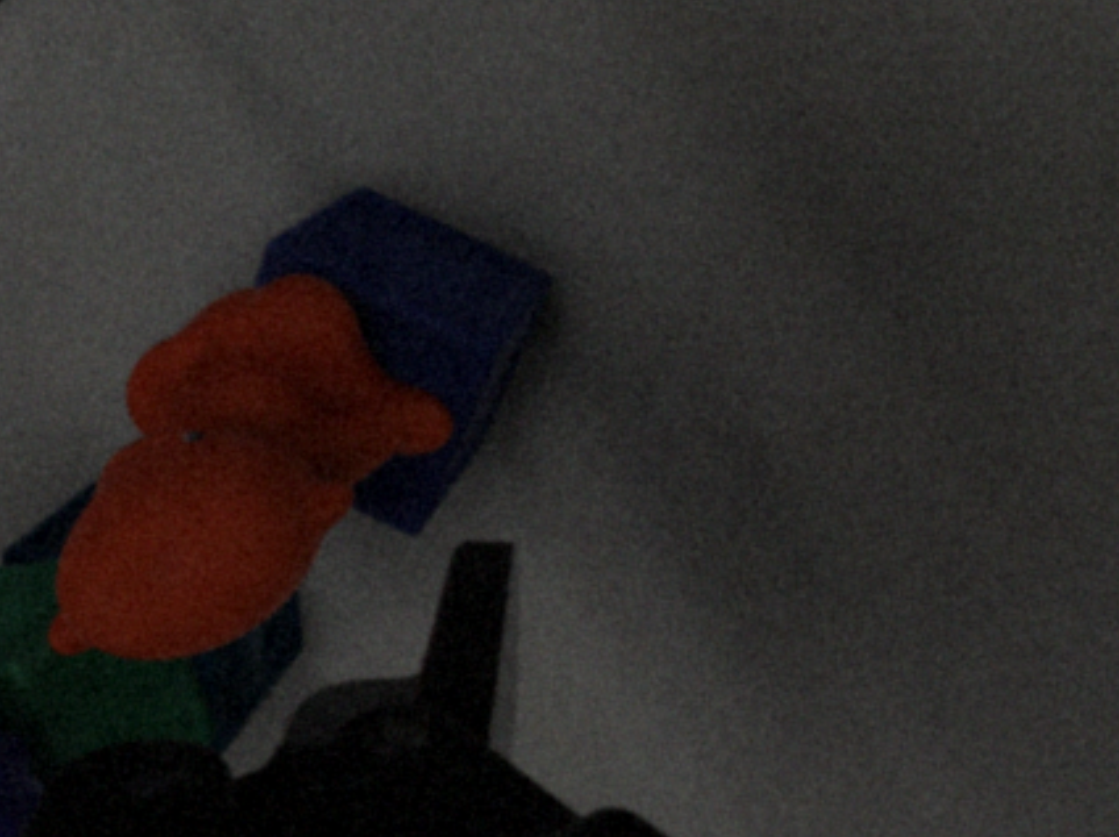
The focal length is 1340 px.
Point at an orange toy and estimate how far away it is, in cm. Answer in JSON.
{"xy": [230, 477], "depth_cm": 23.4}
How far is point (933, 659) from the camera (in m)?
0.349
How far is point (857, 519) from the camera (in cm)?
33.9
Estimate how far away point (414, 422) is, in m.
0.282
